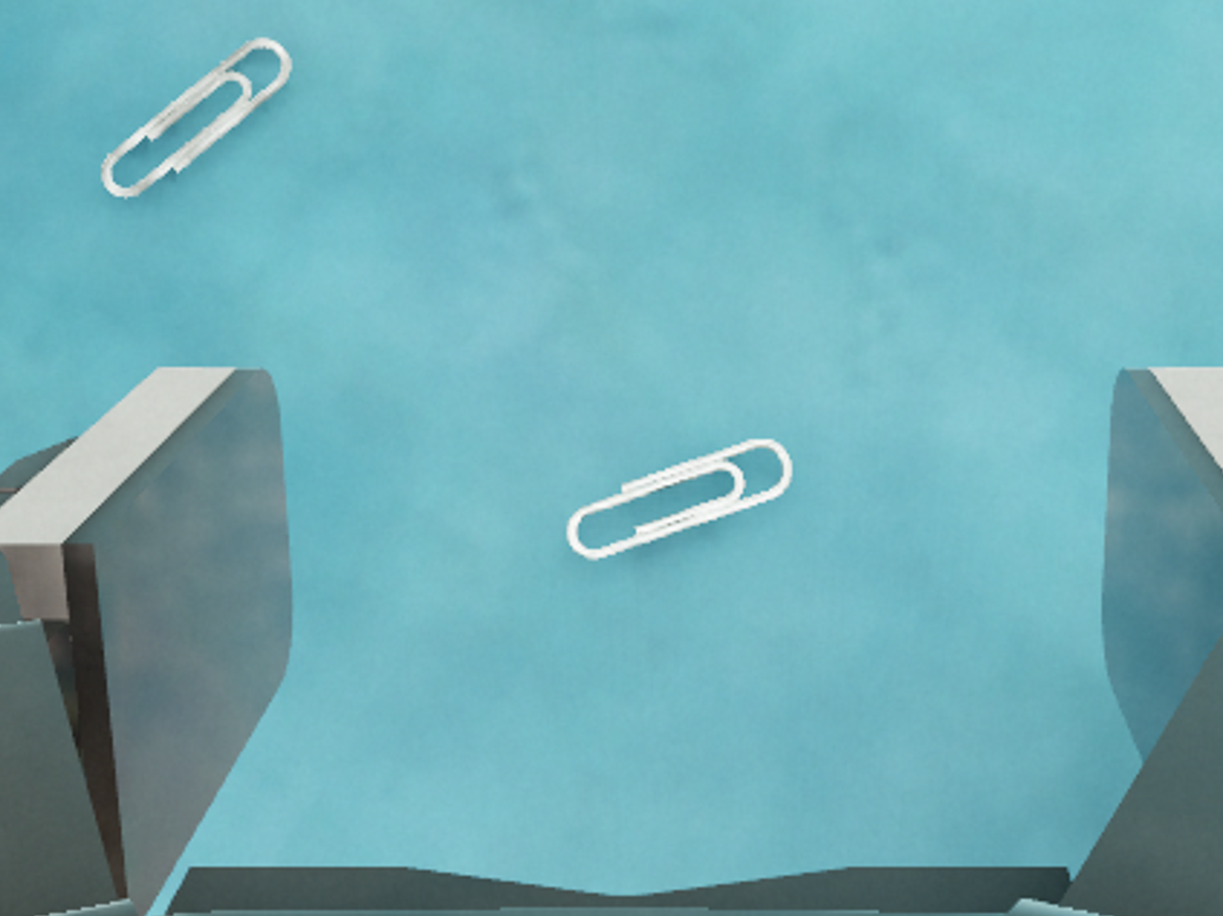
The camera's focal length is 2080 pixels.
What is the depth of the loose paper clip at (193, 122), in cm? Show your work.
Real span ≈ 2.8 cm
Edge pixels: (110, 190), (283, 49)
Apparent span = √((283 − 110)² + (190 − 49)²) = 223 px
Depth = focal length × real span / apparent span = 2080 × 2.8 / 223 = 26.1 cm
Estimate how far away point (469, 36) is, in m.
0.261
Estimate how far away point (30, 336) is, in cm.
25.7
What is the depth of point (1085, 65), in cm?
25.5
